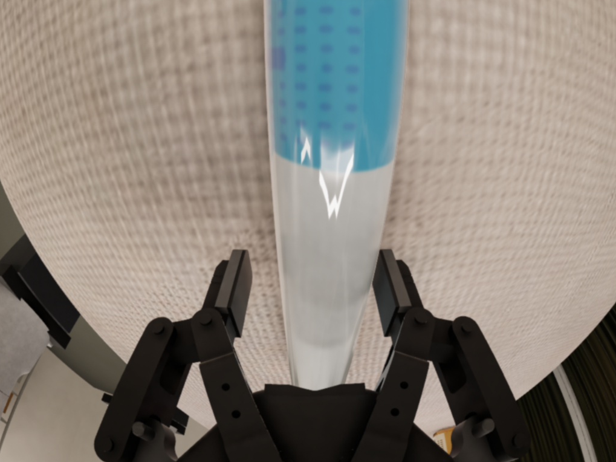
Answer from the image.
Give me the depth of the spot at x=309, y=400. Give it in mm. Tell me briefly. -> The spot at x=309, y=400 lies at roughly 70 mm from the camera.
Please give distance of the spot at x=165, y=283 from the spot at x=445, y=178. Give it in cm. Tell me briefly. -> From the spot at x=165, y=283 to the spot at x=445, y=178 it is 19.2 cm.
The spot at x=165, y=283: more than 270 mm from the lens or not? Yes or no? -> no
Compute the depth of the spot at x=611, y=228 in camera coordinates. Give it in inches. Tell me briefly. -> The spot at x=611, y=228 has a depth from the camera of 5.3 in.
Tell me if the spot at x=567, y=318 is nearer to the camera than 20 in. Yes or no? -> yes
